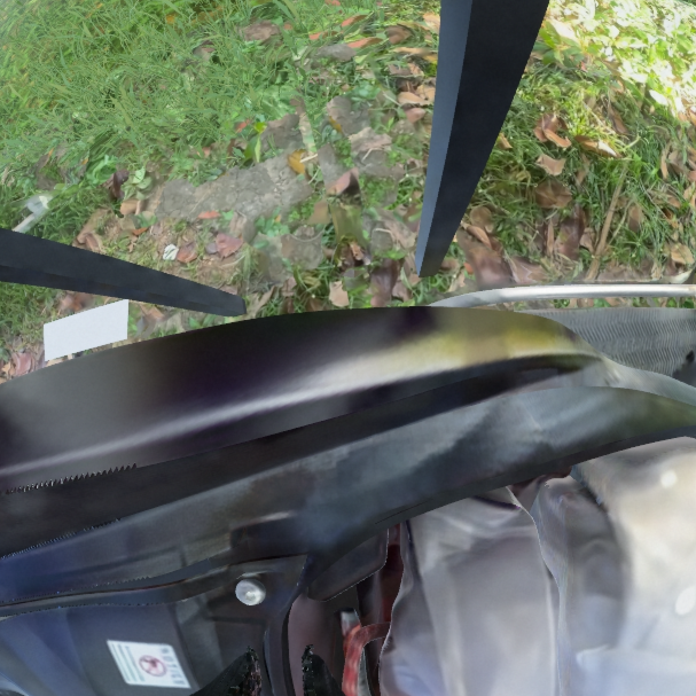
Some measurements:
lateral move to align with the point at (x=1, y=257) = 0.297 m left
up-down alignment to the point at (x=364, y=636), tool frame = 0.065 m down
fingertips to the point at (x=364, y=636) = 0.123 m
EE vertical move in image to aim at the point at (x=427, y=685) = down
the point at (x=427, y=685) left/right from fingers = 0.076 m right
